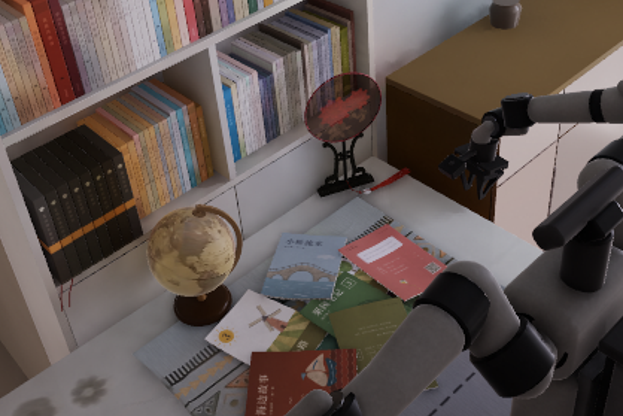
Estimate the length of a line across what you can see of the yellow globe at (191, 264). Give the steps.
Real size ≈ 18.4 cm
Edge pixels: (147, 256), (230, 271)
Size in the image = √((230 − 147)² + (271 − 256)²) = 84 px
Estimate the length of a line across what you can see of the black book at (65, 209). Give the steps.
Real size ≈ 25.2 cm
Edge pixels: (35, 153), (90, 256)
Size in the image = √((90 − 35)² + (256 − 153)²) = 117 px
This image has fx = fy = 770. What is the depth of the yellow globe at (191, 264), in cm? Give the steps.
Depth = focal length × real size ÷ size in the image = 770 × 18.4 ÷ 84 = 168.7 cm
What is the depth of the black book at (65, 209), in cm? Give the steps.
Depth = focal length × real size ÷ size in the image = 770 × 25.2 ÷ 117 = 165.8 cm
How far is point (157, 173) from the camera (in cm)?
177.8
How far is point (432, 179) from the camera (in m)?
2.142
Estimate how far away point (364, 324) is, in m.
1.675
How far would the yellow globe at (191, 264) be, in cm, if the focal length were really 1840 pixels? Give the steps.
Depth = focal length × real size ÷ size in the image = 1840 × 18.4 ÷ 84 = 403.0 cm
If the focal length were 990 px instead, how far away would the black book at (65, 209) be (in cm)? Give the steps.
Depth = focal length × real size ÷ size in the image = 990 × 25.2 ÷ 117 = 213.2 cm
